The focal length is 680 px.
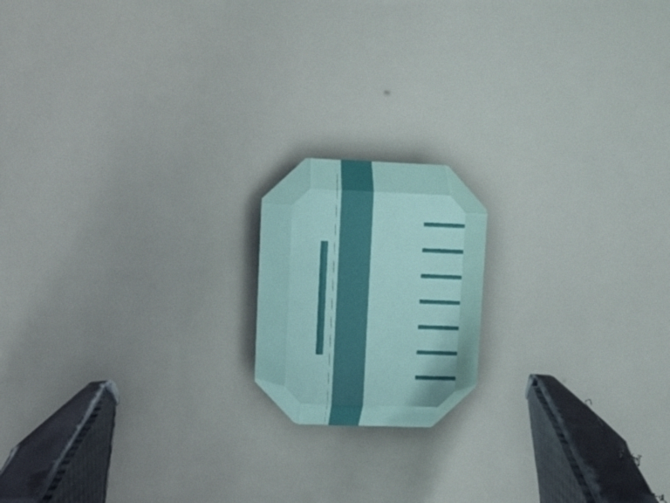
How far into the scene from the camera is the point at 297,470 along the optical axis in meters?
0.155

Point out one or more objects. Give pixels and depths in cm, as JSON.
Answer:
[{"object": "mint green earbud case", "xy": [372, 293], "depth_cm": 13.1}]

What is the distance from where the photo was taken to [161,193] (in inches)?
5.84

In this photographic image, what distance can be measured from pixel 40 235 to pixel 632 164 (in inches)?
5.26

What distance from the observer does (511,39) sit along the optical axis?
0.497ft

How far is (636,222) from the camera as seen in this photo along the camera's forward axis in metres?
0.157

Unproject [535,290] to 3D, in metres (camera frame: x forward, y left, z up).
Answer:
(0.156, -0.046, -0.009)

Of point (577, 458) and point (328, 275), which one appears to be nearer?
point (577, 458)

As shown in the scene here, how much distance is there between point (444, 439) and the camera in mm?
157

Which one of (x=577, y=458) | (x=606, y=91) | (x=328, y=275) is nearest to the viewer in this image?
(x=577, y=458)

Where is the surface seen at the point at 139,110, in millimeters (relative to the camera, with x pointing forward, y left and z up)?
(147, 42, 31)

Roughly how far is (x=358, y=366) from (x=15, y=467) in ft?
0.206

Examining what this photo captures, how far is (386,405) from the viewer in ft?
0.435

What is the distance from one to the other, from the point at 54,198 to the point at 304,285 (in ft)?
0.198

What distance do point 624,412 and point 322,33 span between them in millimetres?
112

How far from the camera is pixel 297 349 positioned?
0.429 feet

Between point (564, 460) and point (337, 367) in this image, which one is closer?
point (564, 460)

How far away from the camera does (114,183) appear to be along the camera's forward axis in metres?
0.148
